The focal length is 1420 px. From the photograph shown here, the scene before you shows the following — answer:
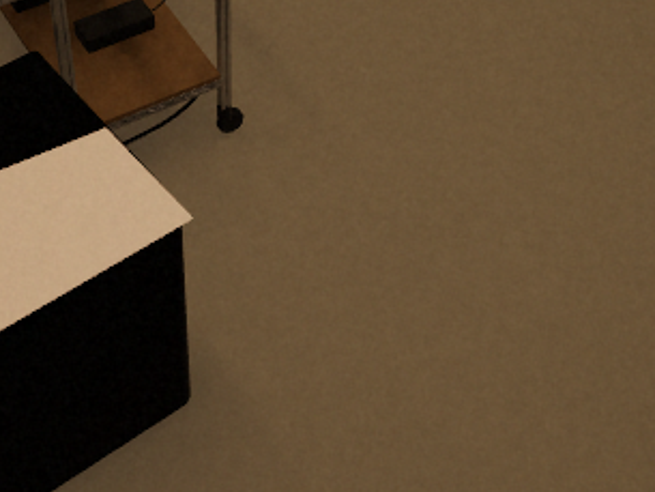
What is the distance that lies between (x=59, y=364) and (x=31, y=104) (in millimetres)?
390

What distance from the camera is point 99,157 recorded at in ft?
6.64

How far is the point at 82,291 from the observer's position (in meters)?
1.92

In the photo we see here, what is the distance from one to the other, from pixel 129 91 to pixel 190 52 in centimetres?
14.5

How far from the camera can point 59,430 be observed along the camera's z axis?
2129 millimetres

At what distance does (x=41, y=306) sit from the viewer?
1866 millimetres

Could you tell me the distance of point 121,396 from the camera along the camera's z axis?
2.19 meters

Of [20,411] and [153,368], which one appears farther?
[153,368]

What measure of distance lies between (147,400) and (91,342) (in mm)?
256

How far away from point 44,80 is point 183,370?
0.51m

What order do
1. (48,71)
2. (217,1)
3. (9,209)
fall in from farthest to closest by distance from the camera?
(217,1), (48,71), (9,209)

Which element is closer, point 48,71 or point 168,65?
point 48,71

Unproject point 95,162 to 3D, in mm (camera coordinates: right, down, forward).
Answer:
(-332, -120, 2019)

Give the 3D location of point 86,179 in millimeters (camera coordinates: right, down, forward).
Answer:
(-341, -94, 1999)

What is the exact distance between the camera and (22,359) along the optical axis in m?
1.94

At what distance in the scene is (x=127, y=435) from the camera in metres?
2.28

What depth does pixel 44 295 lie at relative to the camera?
73.77 inches

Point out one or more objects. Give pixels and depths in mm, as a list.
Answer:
- black box [69, 228]: 1944 mm
